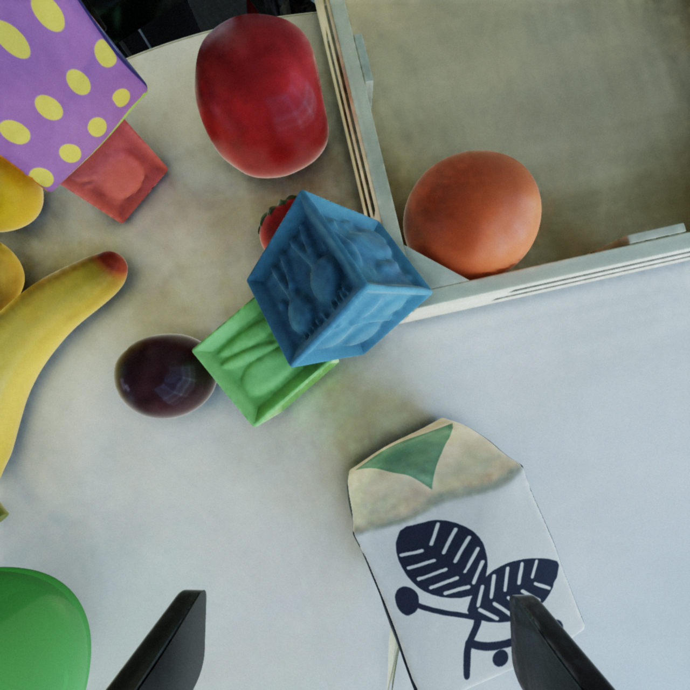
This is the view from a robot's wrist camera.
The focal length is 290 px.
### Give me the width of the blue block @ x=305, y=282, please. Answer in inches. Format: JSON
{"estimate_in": 3.1}

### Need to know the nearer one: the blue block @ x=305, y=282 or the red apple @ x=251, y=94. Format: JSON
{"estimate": "blue block"}

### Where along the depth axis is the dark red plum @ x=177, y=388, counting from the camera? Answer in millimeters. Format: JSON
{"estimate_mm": 162}

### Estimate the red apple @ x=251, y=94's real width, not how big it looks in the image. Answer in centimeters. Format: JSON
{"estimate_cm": 7.0}

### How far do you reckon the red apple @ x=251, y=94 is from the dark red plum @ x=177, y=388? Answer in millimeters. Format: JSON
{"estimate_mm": 161}

